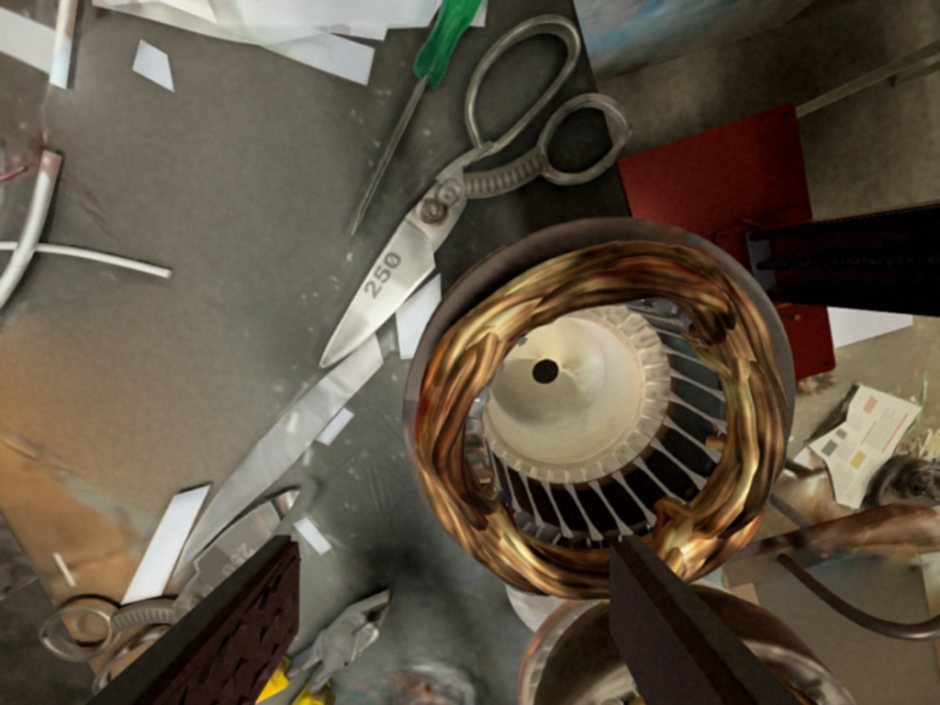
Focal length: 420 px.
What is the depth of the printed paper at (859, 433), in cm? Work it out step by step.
Physical size ≈ 28.5 cm
Edge pixels: (831, 479), (885, 393)
Apparent size = √((885 - 831)² + (479 - 393)²) = 102 px
Depth = focal length · physical size / apparent size = 420 · 28.5 / 102 = 117.4 cm
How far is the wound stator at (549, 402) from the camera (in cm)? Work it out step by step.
Physical size ≈ 11.9 cm
Edge pixels: (405, 386), (791, 430)
Apparent size = √((791 - 405)² + (430 - 386)²) = 388 px
Depth = focal length · physical size / apparent size = 420 · 11.9 / 388 = 12.9 cm
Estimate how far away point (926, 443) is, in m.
1.220
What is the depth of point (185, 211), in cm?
26.4
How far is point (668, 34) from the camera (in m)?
0.888
